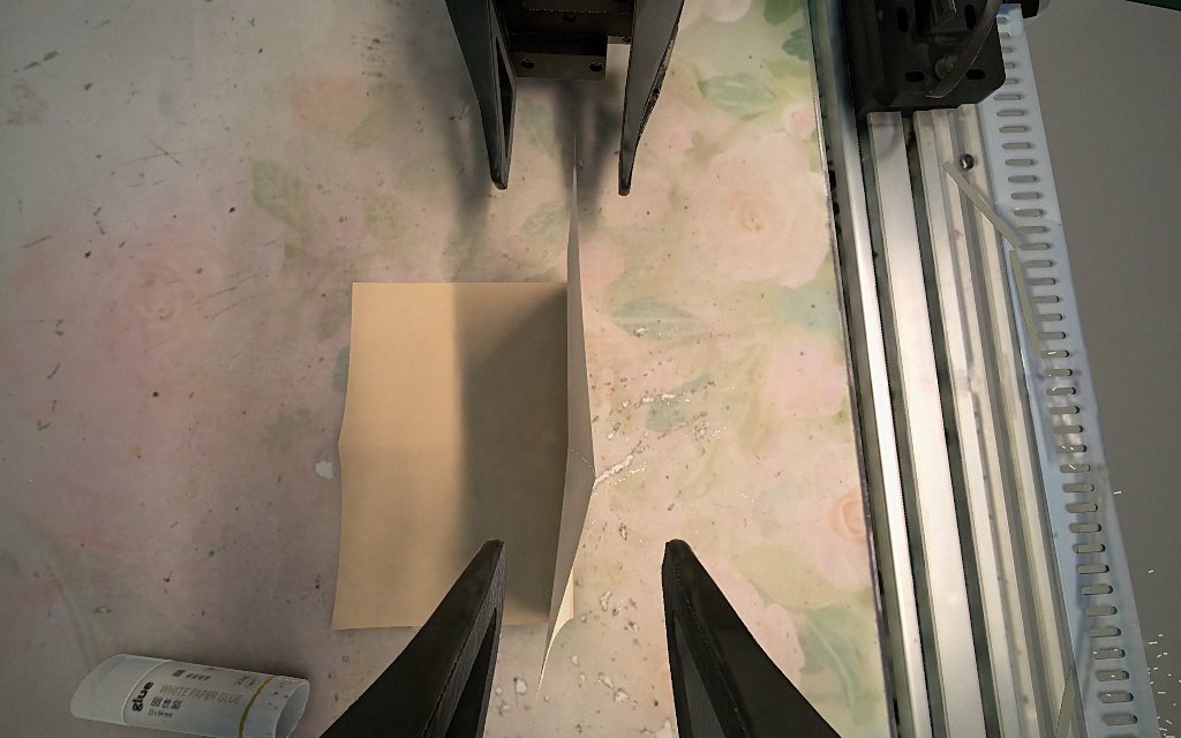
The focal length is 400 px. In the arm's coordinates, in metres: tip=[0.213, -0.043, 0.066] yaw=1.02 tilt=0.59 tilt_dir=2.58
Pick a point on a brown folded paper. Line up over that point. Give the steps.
Brown folded paper: at (431, 487)
Where the gripper would land: (584, 472)
Error right in the image ≈ -0.084 m
Error up in the image ≈ -0.009 m
Image right, in the arm's axes = (cos(yaw), sin(yaw)) = (cos(1.02), sin(1.02)) = (0.523, 0.852)
Image up, in the arm's axes = (-sin(yaw), cos(yaw)) = (-0.852, 0.523)
Move = error right × image right + error up × image up = -0.084 × (0.523, 0.852) + (-0.009) × (-0.852, 0.523) = (-0.036, -0.076) m
Goal = tip + move = (0.213, -0.043) + (-0.036, -0.076) = (0.177, -0.119) m
Length of the move = √((-0.036)² + (-0.076)²) = 0.084 m
Already lined up (within 0.02 m)? 0.084 ≥ 0.02, so no
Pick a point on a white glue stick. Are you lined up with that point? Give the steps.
White glue stick: at (242, 716)
Where the gripper would land: (584, 472)
Error right in the image ≈ -0.159 m
Error up in the image ≈ -0.112 m
Image right, in the arm's axes = (cos(yaw), sin(yaw)) = (cos(1.02), sin(1.02)) = (0.523, 0.852)
Image up, in the arm's axes = (-sin(yaw), cos(yaw)) = (-0.852, 0.523)
Move = error right × image right + error up × image up = -0.159 × (0.523, 0.852) + (-0.112) × (-0.852, 0.523) = (0.012, -0.194) m
Goal = tip + move = (0.213, -0.043) + (0.012, -0.194) = (0.225, -0.237) m
Length of the move = √(0.012² + (-0.194)²) = 0.194 m
Lined up (within 0.02 m)? 0.194 ≥ 0.02, so no
